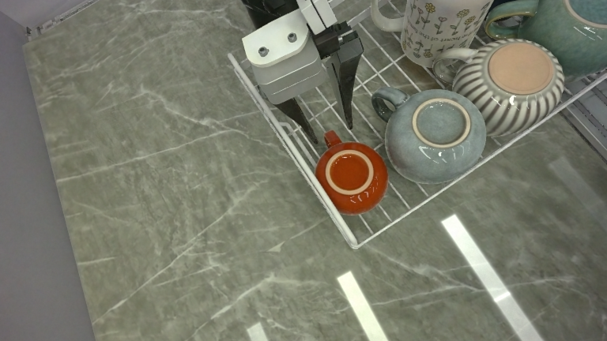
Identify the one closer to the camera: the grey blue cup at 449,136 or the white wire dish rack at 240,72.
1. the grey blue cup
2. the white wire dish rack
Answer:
1
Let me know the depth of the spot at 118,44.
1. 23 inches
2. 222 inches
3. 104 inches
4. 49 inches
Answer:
1
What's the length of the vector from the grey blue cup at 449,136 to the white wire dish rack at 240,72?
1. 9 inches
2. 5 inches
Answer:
1
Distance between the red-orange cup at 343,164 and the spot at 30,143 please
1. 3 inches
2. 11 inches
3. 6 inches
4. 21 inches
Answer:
4
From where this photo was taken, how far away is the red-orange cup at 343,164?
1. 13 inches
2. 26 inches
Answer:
1
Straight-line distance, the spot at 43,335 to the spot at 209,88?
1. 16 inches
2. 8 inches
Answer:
1
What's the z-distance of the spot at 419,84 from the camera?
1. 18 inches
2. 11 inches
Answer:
1
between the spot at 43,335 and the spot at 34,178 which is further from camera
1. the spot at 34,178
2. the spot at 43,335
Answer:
1
